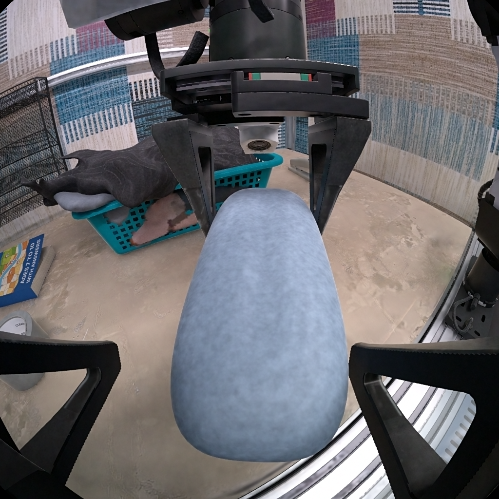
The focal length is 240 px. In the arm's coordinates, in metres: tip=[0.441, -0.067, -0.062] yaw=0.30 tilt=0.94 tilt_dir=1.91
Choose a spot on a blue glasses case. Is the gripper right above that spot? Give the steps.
Blue glasses case: at (252, 260)
Spot straight below the gripper: (233, 380)
Gap right in the image ≈ 0.009 m
Gap up in the image ≈ 0.034 m
Image right, in the arm's axes = (cos(yaw), sin(yaw)) = (cos(0.30), sin(0.30)) = (0.955, 0.296)
Image up, in the arm's axes = (-sin(yaw), cos(yaw)) = (-0.296, 0.955)
Move = gap right * image right + gap up * image up = 0.009 * (0.955, 0.296) + 0.034 * (-0.296, 0.955) = (-0.001, 0.035) m
New position = tip + move = (0.441, -0.067) + (-0.001, 0.035) = (0.440, -0.032) m
Length of the move = sqrt((-0.001)^2 + 0.035^2) = 0.035 m
Lined up (within 0.02 m)? 0.035 >= 0.02, so no
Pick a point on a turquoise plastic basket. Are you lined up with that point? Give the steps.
Turquoise plastic basket: at (96, 220)
Spot straight below the gripper: (233, 380)
Gap right in the image ≈ -0.216 m
Gap up in the image ≈ 0.216 m
Image right, in the arm's axes = (cos(yaw), sin(yaw)) = (cos(0.30), sin(0.30)) = (0.955, 0.296)
Image up, in the arm's axes = (-sin(yaw), cos(yaw)) = (-0.296, 0.955)
Move = gap right * image right + gap up * image up = -0.216 * (0.955, 0.296) + 0.216 * (-0.296, 0.955) = (-0.270, 0.142) m
New position = tip + move = (0.441, -0.067) + (-0.270, 0.142) = (0.171, 0.075) m
Length of the move = sqrt((-0.270)^2 + 0.142^2) = 0.305 m
Lined up (within 0.02 m)? 0.305 >= 0.02, so no
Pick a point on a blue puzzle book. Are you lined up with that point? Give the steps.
Blue puzzle book: at (27, 279)
Spot straight below the gripper: (233, 380)
Gap right in the image ≈ -0.378 m
Gap up in the image ≈ 0.148 m
Image right, in the arm's axes = (cos(yaw), sin(yaw)) = (cos(0.30), sin(0.30)) = (0.955, 0.296)
Image up, in the arm's axes = (-sin(yaw), cos(yaw)) = (-0.296, 0.955)
Move = gap right * image right + gap up * image up = -0.378 * (0.955, 0.296) + 0.148 * (-0.296, 0.955) = (-0.405, 0.029) m
New position = tip + move = (0.441, -0.067) + (-0.405, 0.029) = (0.036, -0.038) m
Length of the move = sqrt((-0.405)^2 + 0.029^2) = 0.406 m
Lined up (within 0.02 m)? 0.406 >= 0.02, so no
